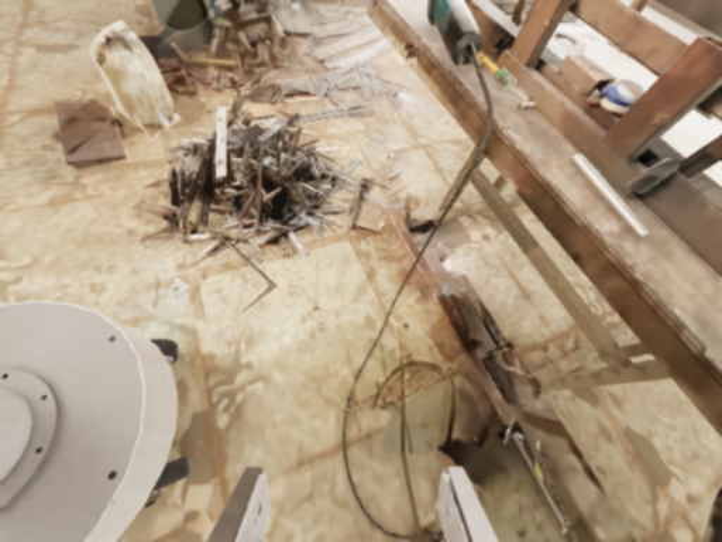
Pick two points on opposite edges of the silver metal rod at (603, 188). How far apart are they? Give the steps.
True size ≈ 15.0 cm
Edges: (574, 155), (645, 235)
Size in pixels = √((645 - 574)² + (235 - 155)²) = 107 px
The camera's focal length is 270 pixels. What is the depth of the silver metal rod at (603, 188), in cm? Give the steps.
Depth = focal length × true size / size in pixels = 270 × 15.0 / 107 = 37.9 cm
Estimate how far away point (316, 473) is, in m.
0.777
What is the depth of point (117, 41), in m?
0.966
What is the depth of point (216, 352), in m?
0.888
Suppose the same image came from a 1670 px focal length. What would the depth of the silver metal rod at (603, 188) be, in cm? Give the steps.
Depth = focal length × true size / size in pixels = 1670 × 15.0 / 107 = 234.1 cm
